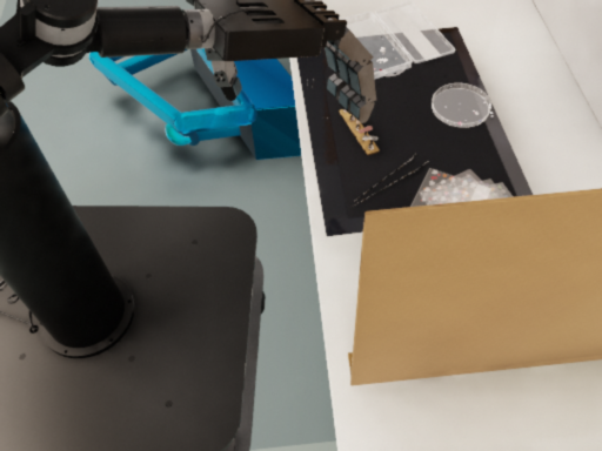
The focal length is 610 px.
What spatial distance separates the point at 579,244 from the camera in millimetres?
552

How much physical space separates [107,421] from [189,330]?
0.224 metres

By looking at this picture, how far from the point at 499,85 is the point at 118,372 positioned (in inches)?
35.25

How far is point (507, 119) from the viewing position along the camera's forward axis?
3.446ft

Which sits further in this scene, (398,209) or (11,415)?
(11,415)

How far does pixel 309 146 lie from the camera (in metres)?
1.030

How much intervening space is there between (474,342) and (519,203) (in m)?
0.268

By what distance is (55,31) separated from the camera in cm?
54.9

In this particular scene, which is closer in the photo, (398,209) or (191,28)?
(398,209)

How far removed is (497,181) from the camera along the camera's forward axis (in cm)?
97.1

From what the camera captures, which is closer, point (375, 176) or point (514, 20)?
point (375, 176)

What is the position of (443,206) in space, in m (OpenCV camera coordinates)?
(0.113, -0.015, 0.485)

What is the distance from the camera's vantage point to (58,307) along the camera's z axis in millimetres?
1066

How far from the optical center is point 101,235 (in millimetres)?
1371

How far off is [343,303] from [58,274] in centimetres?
48.3

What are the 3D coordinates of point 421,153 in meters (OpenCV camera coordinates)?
(0.200, -0.120, 1.011)

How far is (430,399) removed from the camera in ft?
2.531
